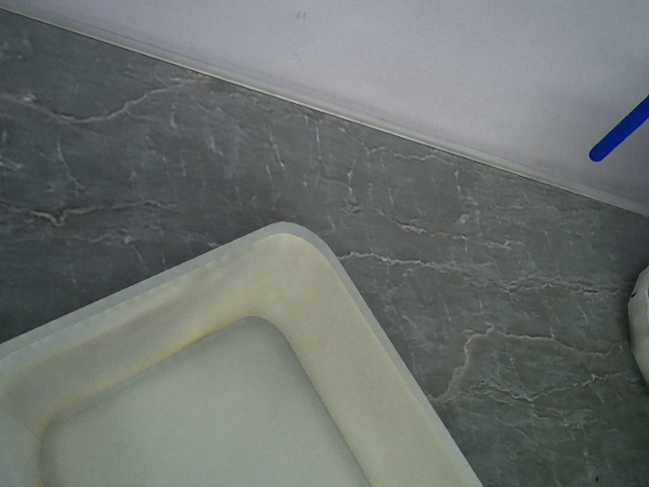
[request] In terms of depth, which comes first from the camera: the spot at (334, 250) or the spot at (606, 137)? Tell me briefly.
[reply] The spot at (606, 137) is closer to the camera.
[request] Say the depth of the spot at (529, 281). Use centimeters. Tell me briefly.
[reply] Its depth is about 35.9 cm.
[request] I want to know how far the spot at (382, 128) is from the camera. Use centimeters. Tell me briefly.
[reply] The depth is 40.3 cm.
[request] Tell me the distance from the viewpoint to the spot at (101, 74). Use centimeters. Tell me briefly.
[reply] Roughly 34.3 cm from the viewpoint.
[request] Give me the depth of the spot at (320, 306). Use centimeters. Tell me briefly.
[reply] Roughly 25.5 cm from the viewpoint.
[request] Please give distance of the spot at (334, 250) from the spot at (101, 74). Use centimeters. Tell me briefly.
[reply] ~17.6 cm
[request] At what distance from the camera does the spot at (51, 268) appear? Use centimeters. Tell me briefly.
[reply] Around 27.7 cm.
[request] Please estimate how far the spot at (529, 281) lies from the spot at (51, 268). Use centimeters. Tell me briefly.
[reply] approx 27.4 cm
